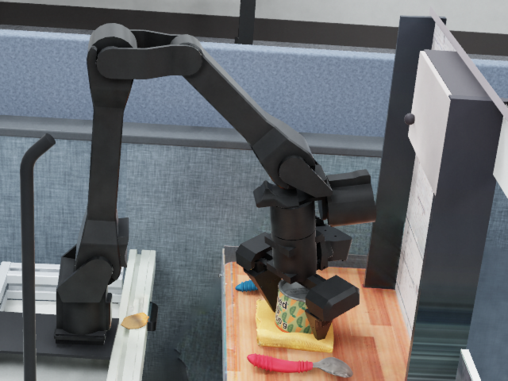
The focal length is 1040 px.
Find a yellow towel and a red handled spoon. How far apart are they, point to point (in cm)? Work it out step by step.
Yellow towel: pixel (270, 336), depth ≈ 135.9 cm
Red handled spoon: pixel (271, 363), depth ≈ 131.2 cm
Offset in the image plane ≈ 2.7 cm
Depth offset = 135.9 − 131.2 = 4.7 cm
Straight-line distance = √(offset in the image plane² + depth offset²) = √(2.7² + 4.7²) = 5.4 cm
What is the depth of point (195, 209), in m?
1.577
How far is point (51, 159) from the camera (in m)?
1.537
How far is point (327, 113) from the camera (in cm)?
157.2
